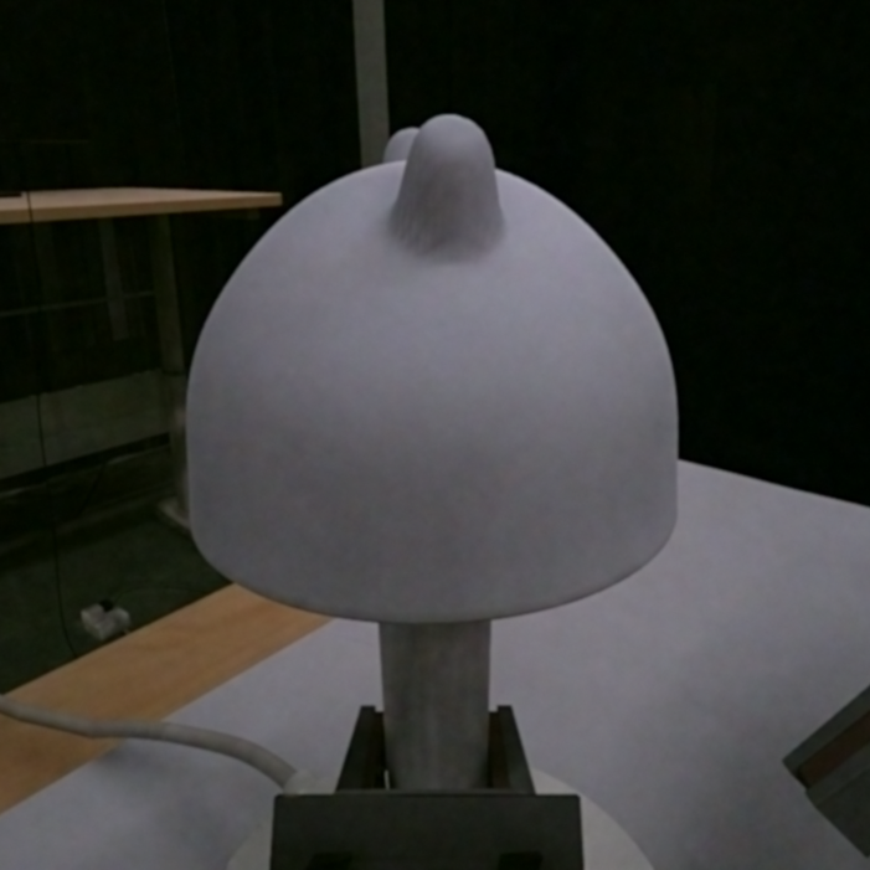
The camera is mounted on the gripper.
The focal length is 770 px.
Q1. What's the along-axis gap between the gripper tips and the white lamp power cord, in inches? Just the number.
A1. 3.9

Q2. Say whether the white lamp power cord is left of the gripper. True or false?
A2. True

